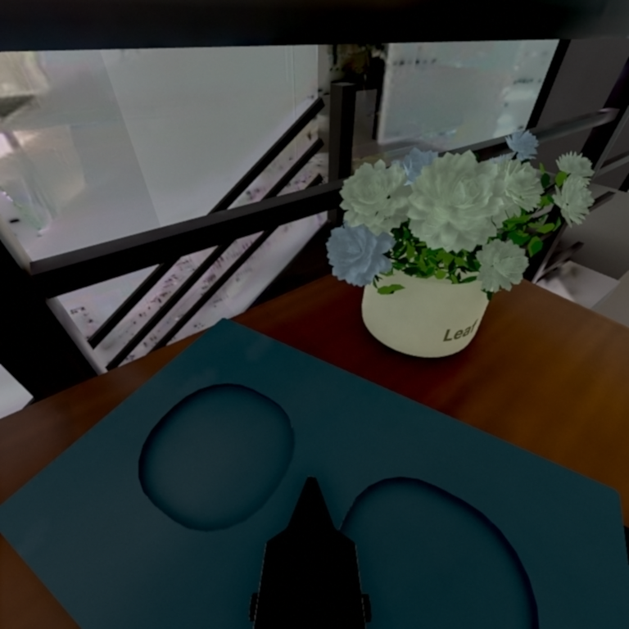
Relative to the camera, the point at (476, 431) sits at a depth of 166 millimetres.
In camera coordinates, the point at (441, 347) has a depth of 267 millimetres.
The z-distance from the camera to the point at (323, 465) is 153 millimetres.
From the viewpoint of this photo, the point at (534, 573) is 122 millimetres away.
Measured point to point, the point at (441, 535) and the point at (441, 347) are 157 millimetres apart.
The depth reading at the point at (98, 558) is 126 millimetres.
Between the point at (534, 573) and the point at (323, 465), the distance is 90 millimetres.
